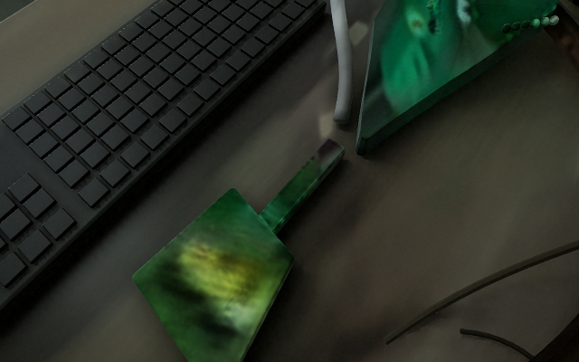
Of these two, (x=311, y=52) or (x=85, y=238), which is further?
(x=311, y=52)

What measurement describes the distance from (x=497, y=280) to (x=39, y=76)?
14.85 inches

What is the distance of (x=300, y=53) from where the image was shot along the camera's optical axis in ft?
1.238

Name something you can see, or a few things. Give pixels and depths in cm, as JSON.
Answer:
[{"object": "thick white cord", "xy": [342, 23], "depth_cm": 35.0}]

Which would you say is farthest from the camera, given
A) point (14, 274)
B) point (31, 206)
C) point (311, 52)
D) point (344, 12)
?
point (311, 52)

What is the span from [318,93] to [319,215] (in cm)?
11.0

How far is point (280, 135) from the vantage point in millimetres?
335

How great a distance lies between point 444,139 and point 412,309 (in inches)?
5.41

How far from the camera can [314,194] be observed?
0.311 meters

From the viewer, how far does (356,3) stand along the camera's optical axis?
16.18 inches

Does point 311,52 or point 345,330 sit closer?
point 345,330

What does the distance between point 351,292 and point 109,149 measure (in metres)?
0.196

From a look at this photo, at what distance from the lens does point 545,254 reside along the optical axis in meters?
0.266

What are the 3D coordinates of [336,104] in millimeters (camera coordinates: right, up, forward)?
(38, 62, 351)

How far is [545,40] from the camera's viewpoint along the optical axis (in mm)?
393

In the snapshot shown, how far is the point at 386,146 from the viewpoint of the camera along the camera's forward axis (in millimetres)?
333

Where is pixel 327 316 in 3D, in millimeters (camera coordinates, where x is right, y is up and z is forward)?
(23, -85, 270)

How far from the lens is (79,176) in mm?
295
